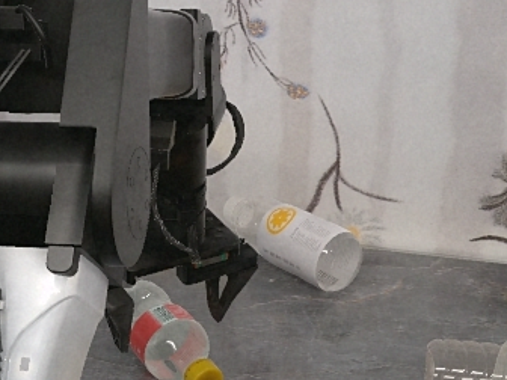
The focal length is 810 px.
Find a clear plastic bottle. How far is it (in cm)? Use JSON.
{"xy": [153, 330], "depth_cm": 70.8}
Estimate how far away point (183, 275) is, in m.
0.659
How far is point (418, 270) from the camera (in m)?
0.889
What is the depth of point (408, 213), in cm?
95.4
